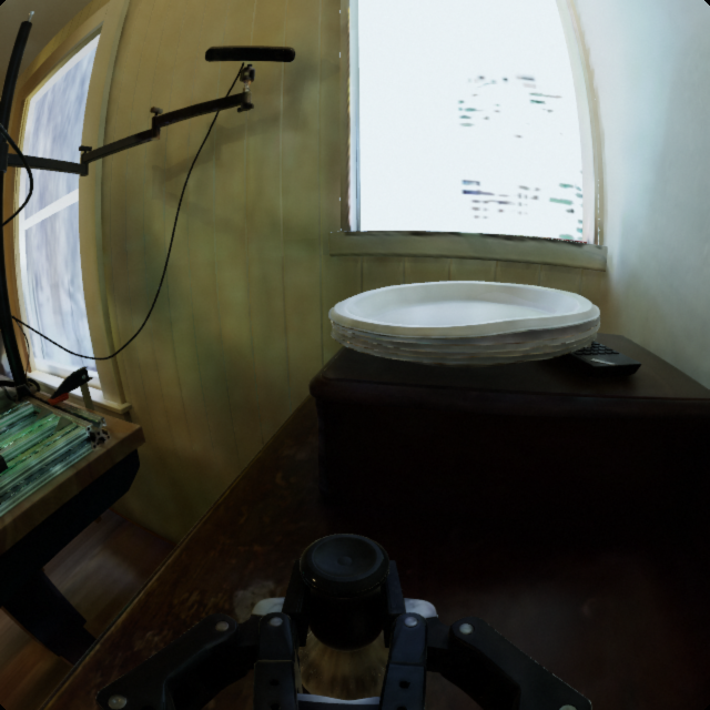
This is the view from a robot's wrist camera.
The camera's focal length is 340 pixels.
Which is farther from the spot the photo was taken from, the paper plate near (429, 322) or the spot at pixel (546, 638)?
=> paper plate near (429, 322)
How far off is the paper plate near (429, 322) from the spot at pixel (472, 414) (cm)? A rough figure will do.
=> 12
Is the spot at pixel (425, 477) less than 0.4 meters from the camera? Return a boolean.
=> True
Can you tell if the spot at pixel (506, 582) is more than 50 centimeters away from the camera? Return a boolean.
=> False
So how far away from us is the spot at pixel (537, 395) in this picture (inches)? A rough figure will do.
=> 9
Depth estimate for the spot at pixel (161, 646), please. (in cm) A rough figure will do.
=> 14
